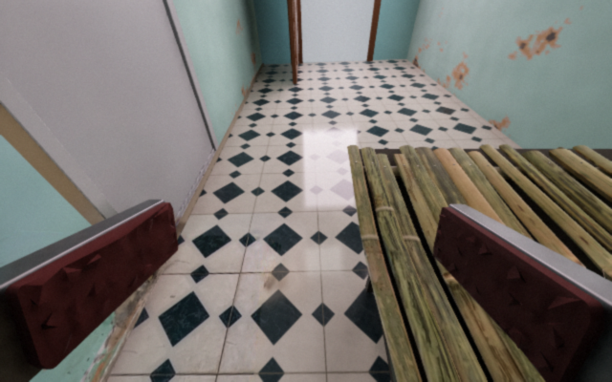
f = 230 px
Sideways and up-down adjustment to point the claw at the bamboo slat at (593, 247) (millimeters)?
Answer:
right by 361, down by 123
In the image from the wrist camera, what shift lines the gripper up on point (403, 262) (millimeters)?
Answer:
right by 114, down by 133
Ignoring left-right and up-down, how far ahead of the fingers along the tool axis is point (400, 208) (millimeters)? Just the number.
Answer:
278
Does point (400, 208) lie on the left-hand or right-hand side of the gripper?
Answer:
right
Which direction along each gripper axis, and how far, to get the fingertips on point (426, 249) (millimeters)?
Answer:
right by 164, down by 143, forward by 234
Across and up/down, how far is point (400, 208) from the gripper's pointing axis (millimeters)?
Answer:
right by 138, down by 98
